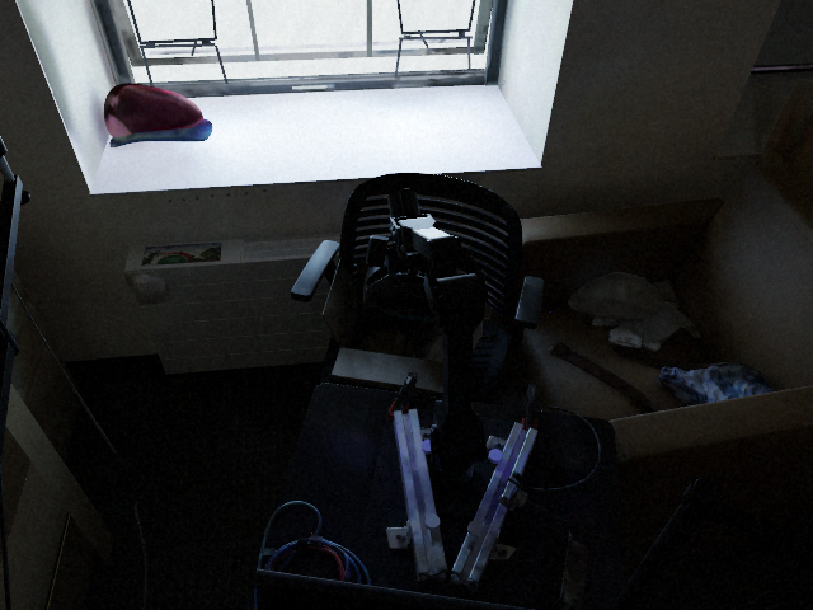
Quick one: is the grey cap seen at (x=620, y=287) under 0.32m wide? True or false?
Answer: True
Tell me how far into the scene the grey cap seen at (x=620, y=287) sits, measured from the camera. Use m. Use a full sentence.
Answer: The grey cap seen at (x=620, y=287) is at a depth of 1.77m.
Work out how long the grey cap seen at (x=620, y=287) is. Use m. Use a full sentence.
Answer: The estimated length of the grey cap seen at (x=620, y=287) is 0.28m.
Tell me the distance from the camera to the belt seen at (x=628, y=390). Use m. Use a full sentence.
Answer: The camera is separated from the belt seen at (x=628, y=390) by 1.65m.
